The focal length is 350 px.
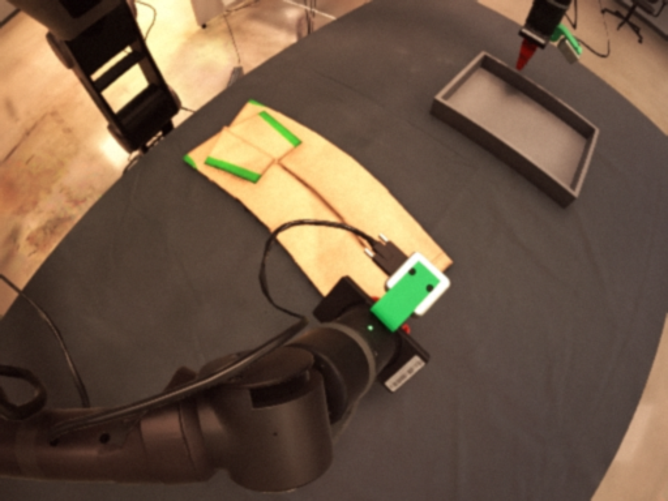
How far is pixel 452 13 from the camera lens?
687 millimetres

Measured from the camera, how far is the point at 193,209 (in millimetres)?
474

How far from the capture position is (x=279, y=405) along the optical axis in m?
0.140

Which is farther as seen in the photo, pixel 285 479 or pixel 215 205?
pixel 215 205

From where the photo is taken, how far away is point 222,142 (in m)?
0.502

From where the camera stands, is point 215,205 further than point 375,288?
Yes

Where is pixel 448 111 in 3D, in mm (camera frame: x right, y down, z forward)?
(185, -226, 511)

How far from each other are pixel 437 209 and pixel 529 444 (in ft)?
1.149

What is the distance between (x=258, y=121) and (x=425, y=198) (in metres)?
0.286

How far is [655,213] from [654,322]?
0.780 ft

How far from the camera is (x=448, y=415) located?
14.63 inches

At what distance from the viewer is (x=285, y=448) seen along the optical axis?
0.139m

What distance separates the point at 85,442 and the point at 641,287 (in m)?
0.717

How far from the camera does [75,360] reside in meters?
0.385

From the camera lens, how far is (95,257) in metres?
0.445

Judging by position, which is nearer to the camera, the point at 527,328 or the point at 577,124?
the point at 527,328

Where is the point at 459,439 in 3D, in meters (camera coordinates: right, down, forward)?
(0.153, 0.230, 0.360)

